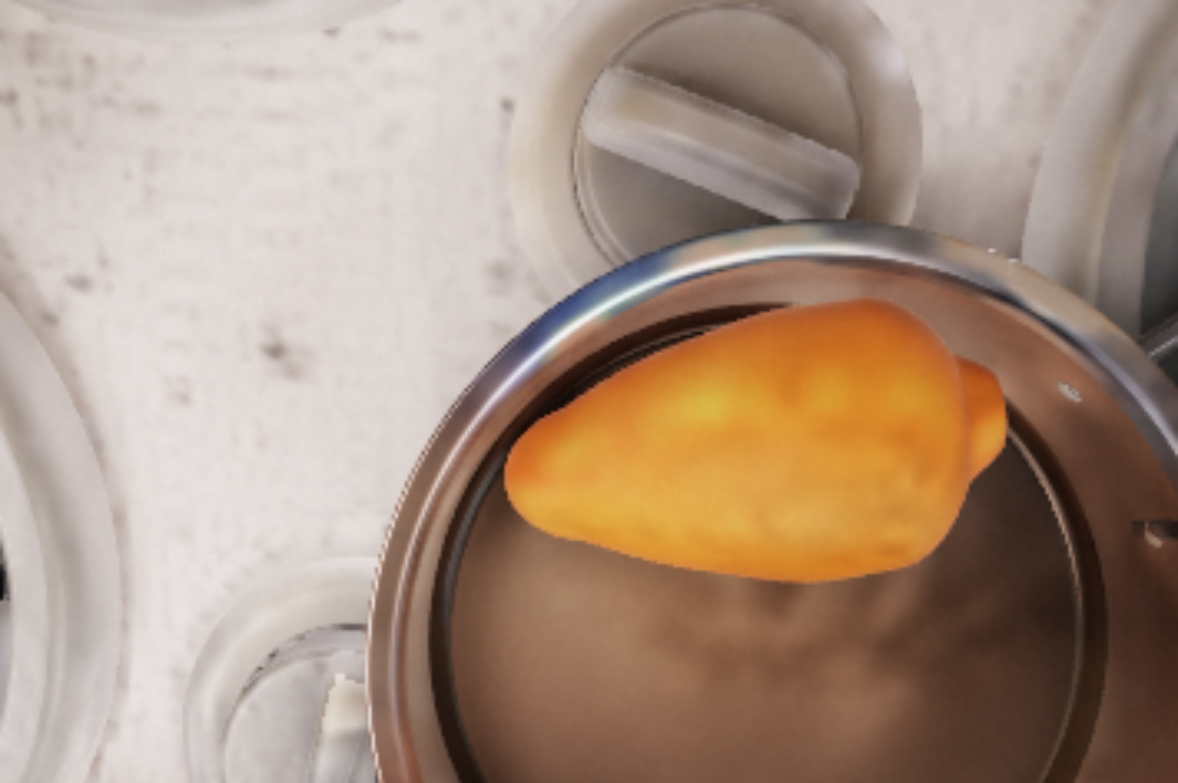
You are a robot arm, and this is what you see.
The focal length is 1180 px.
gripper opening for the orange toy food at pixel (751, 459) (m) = 0.029
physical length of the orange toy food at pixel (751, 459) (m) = 0.056
